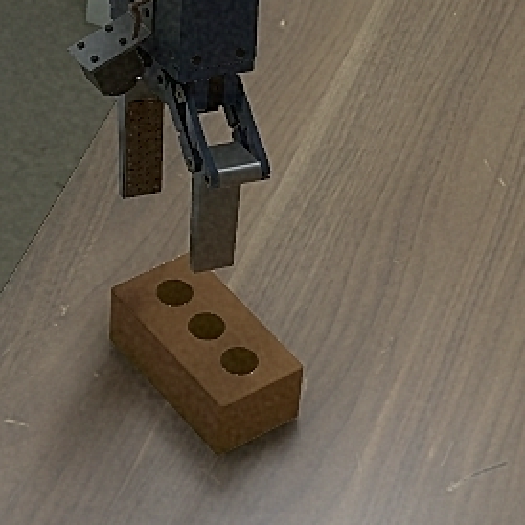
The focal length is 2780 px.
> Give your best guess for how wide the brown block at x=223, y=340 is.
[a] 0.11m [b] 0.06m
[b] 0.06m
> Let me know the length of the brown block at x=223, y=340.
[a] 0.05m [b] 0.11m [c] 0.07m [d] 0.04m
[b] 0.11m
> What is the distance between the camera and the brown block at x=223, y=340?
[a] 1.43m [b] 0.96m [c] 0.65m [d] 2.11m
[a] 1.43m
